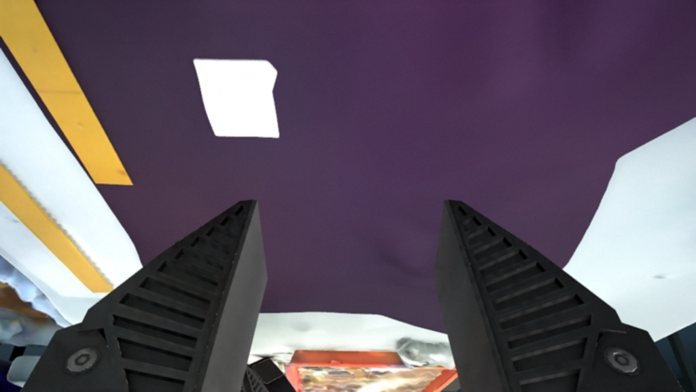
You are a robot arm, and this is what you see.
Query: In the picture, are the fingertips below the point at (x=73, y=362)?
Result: No.
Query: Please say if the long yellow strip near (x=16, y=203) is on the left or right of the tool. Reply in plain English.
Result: Hmm, left.
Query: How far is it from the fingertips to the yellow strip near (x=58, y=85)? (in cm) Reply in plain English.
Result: About 21.0 cm straight-line.
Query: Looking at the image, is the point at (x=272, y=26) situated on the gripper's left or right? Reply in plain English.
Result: Left for the point at (x=272, y=26).
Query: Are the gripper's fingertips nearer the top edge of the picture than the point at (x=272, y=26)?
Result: No.
